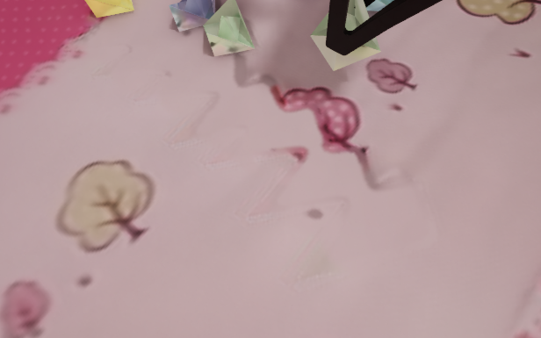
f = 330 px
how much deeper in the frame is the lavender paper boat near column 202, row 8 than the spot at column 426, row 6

0.147 metres.

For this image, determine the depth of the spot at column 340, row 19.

0.192 metres.

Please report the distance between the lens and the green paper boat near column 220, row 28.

0.289 metres.

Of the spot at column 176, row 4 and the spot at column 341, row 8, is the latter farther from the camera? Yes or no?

No.

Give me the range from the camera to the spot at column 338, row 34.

0.200 metres.

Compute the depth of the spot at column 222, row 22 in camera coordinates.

0.287 metres.

